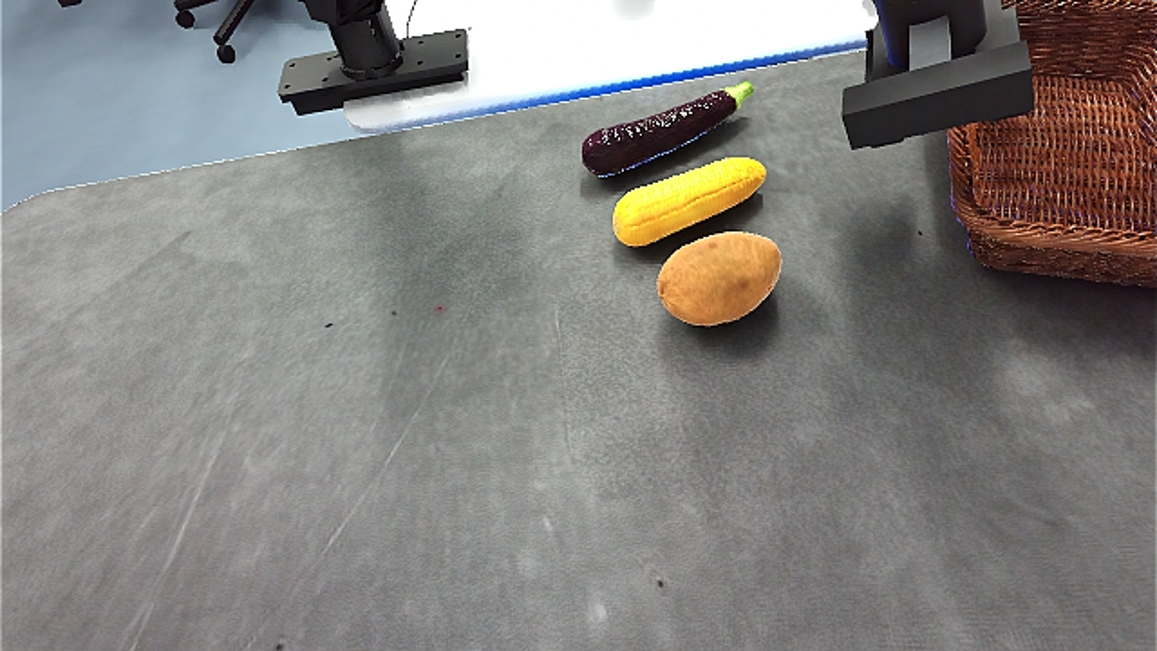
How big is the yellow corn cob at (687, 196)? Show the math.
Real size ~ 13.1 cm
Edges: (614, 228), (762, 164)
Apparent size = sqrt((762 - 614)**2 + (228 - 164)**2) = 161 px
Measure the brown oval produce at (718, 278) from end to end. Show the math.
Real size ~ 8.6 cm
Edges: (658, 292), (780, 265)
Apparent size = sqrt((780 - 658)**2 + (292 - 265)**2) = 125 px
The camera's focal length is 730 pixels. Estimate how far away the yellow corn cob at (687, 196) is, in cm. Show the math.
Depth = focal length * real size / apparent size = 730 * 13.1 / 161 = 59.4 cm
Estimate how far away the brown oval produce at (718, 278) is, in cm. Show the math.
Depth = focal length * real size / apparent size = 730 * 8.6 / 125 = 50.2 cm
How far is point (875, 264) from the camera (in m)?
0.542
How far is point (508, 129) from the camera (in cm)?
70.3
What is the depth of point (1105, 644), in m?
0.368
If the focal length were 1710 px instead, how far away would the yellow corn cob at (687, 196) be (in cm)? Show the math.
Depth = focal length * real size / apparent size = 1710 * 13.1 / 161 = 139.1 cm
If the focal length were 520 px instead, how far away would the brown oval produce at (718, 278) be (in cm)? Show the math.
Depth = focal length * real size / apparent size = 520 * 8.6 / 125 = 35.8 cm
